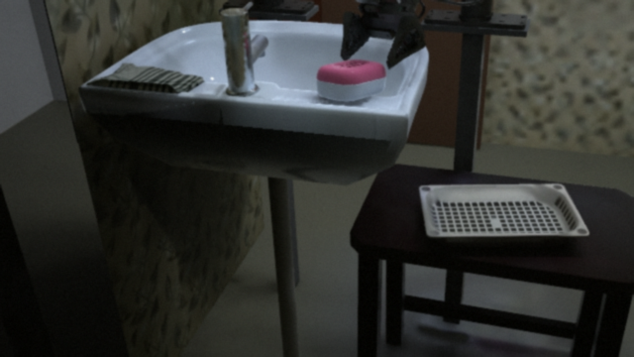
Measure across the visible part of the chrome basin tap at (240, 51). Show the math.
Real span: about 4.1 cm
Opposite edges: (225, 53), (251, 51)
Span in pixels = sqrt((251 - 225)^2 + (53 - 51)^2) = 26 px
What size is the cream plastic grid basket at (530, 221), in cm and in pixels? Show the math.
Real span: about 27.8 cm
Opposite edges: (423, 216), (579, 214)
Span in pixels = sqrt((579 - 423)^2 + (216 - 214)^2) = 156 px
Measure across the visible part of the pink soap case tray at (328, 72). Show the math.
Real span: about 11.4 cm
Opposite edges: (318, 72), (386, 72)
Span in pixels = 386 - 318 = 68 px
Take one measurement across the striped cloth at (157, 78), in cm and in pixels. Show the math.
Real span: about 16.8 cm
Opposite edges: (109, 74), (202, 83)
Span in pixels = sqrt((202 - 109)^2 + (83 - 74)^2) = 93 px
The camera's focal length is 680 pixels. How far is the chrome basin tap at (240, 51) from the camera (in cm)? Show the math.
Depth = focal length * real span / span in pixels = 680 * 4.1 / 26 = 107.2 cm
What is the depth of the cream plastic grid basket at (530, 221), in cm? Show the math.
Depth = focal length * real span / span in pixels = 680 * 27.8 / 156 = 121.2 cm
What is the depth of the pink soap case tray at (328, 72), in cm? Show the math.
Depth = focal length * real span / span in pixels = 680 * 11.4 / 68 = 114.0 cm
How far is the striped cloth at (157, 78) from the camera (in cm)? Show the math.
Depth = focal length * real span / span in pixels = 680 * 16.8 / 93 = 122.8 cm
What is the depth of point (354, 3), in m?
2.435
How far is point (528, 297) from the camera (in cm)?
184.4
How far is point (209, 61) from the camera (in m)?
1.394
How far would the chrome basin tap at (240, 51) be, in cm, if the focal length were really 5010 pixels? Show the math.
Depth = focal length * real span / span in pixels = 5010 * 4.1 / 26 = 790.0 cm
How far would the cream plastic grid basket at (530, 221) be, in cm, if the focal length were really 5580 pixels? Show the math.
Depth = focal length * real span / span in pixels = 5580 * 27.8 / 156 = 994.4 cm
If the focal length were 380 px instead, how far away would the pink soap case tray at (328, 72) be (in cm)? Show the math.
Depth = focal length * real span / span in pixels = 380 * 11.4 / 68 = 63.7 cm
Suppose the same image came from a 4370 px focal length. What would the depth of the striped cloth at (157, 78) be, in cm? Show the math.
Depth = focal length * real span / span in pixels = 4370 * 16.8 / 93 = 789.4 cm
